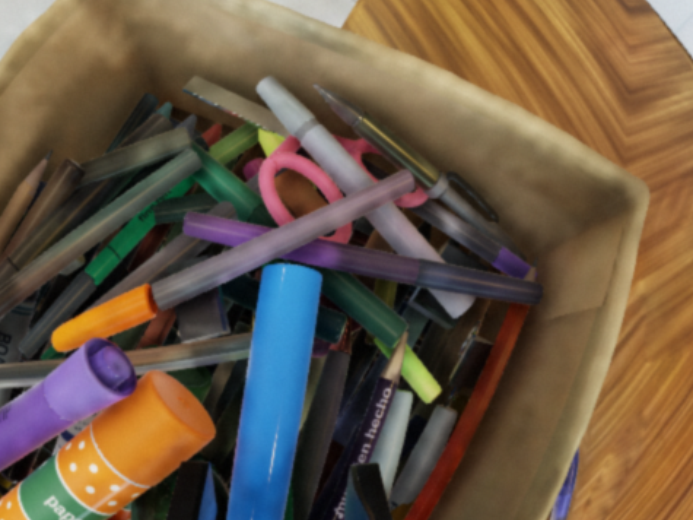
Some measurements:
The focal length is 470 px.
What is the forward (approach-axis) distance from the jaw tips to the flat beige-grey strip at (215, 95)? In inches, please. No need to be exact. 4 inches more.
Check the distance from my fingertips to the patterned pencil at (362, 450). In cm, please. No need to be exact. It's 4 centimeters.
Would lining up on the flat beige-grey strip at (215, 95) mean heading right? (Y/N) N
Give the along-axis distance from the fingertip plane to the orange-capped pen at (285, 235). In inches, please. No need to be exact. Looks like 2 inches.
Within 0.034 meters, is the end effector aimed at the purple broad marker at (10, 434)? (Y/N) N
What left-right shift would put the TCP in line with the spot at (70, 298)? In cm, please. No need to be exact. Close to 7 centimeters to the left.
